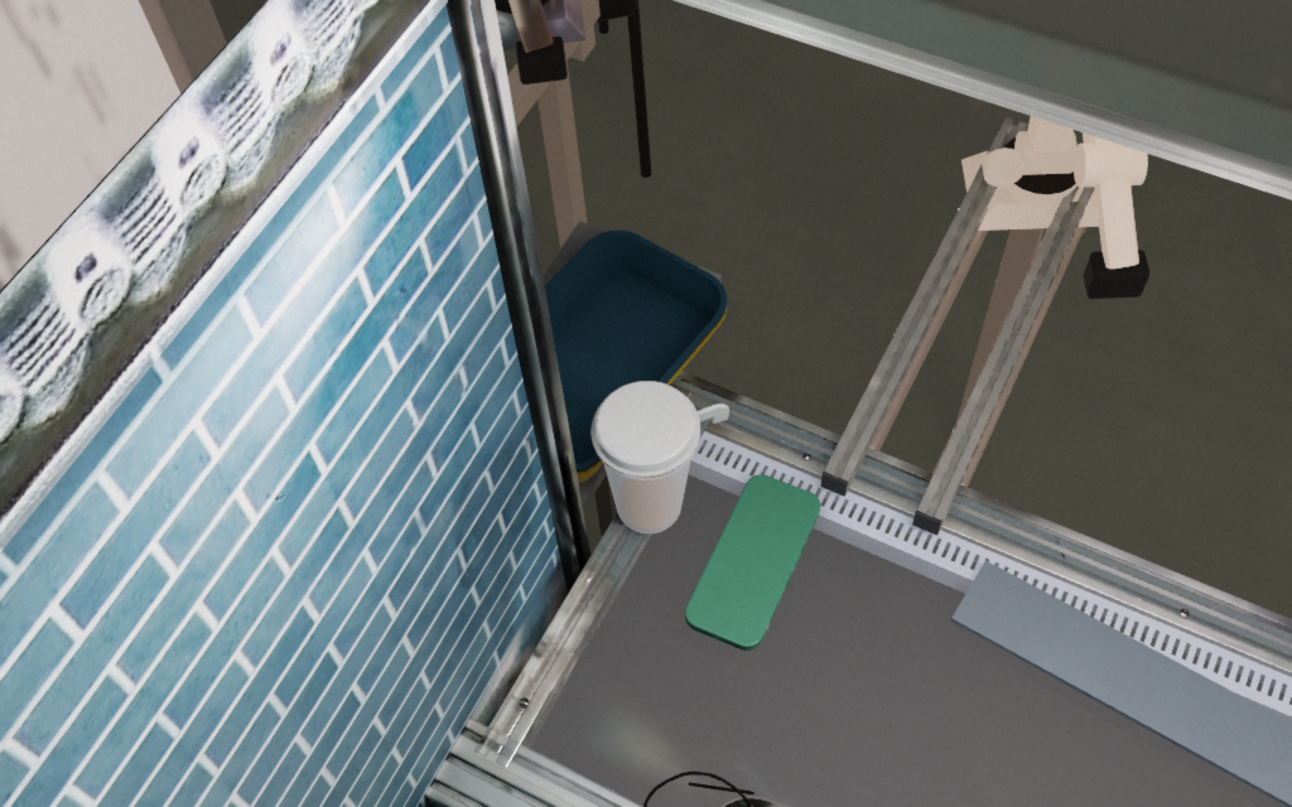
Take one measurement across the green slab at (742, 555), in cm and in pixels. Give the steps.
True size ≈ 8.9 cm
Endpoints: (716, 544), (791, 578)
Size in pixels = √((791 − 716)² + (578 − 544)²) = 82 px
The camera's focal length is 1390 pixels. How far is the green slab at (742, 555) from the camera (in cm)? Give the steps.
Distance = focal length × true size / size in pixels = 1390 × 8.9 / 82 = 150.9 cm
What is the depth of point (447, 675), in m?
1.314
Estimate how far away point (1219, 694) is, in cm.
141.0
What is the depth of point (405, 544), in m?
1.109
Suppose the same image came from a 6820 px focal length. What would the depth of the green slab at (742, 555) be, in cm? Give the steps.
Distance = focal length × true size / size in pixels = 6820 × 8.9 / 82 = 740.2 cm
